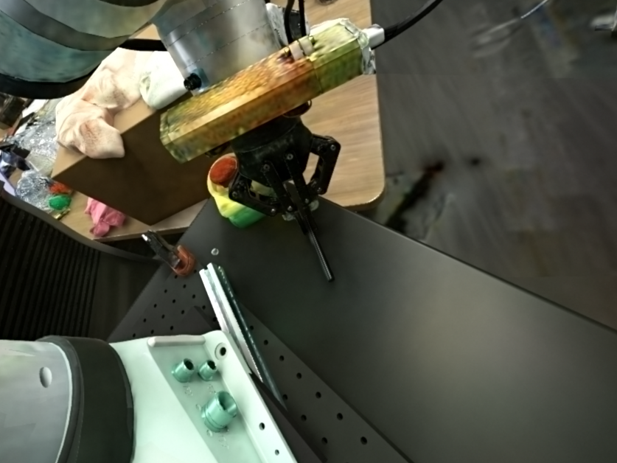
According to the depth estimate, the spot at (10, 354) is 148 millimetres from the camera.
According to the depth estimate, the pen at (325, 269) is 314 millimetres from the camera.
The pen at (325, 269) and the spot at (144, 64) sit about 554 millimetres from each other.
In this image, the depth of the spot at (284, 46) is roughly 230 millimetres.
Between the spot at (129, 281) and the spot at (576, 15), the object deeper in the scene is the spot at (576, 15).
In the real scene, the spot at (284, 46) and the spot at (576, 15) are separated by 1863 millimetres, point to point.
